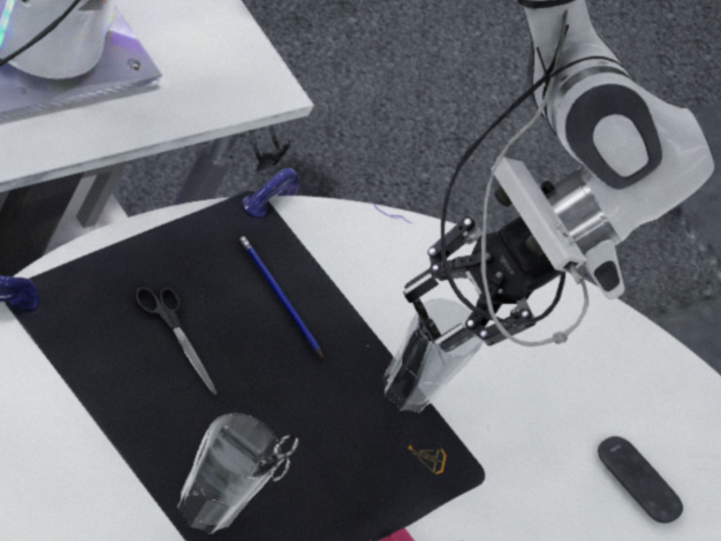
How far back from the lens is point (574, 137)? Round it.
9 feet

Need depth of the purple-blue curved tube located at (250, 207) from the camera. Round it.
10 feet

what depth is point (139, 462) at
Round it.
9 feet

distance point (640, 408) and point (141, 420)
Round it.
2 feet

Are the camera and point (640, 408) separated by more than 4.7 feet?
Yes

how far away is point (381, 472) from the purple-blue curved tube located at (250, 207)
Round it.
1 foot

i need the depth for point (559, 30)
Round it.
9 feet

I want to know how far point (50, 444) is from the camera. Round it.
9 feet

